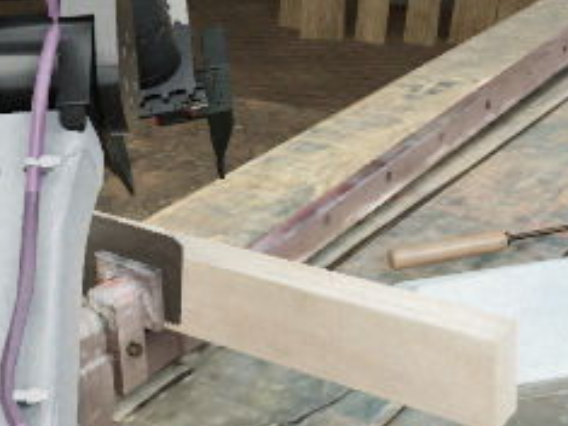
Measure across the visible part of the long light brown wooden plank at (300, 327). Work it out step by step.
Physical size ≈ 6.7 cm
Endpoints: (290, 367), (316, 268)
Apparent size = √((316 − 290)² + (367 − 268)²) = 102 px
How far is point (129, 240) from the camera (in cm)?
76.9
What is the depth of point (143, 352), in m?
0.784
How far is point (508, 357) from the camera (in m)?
0.628
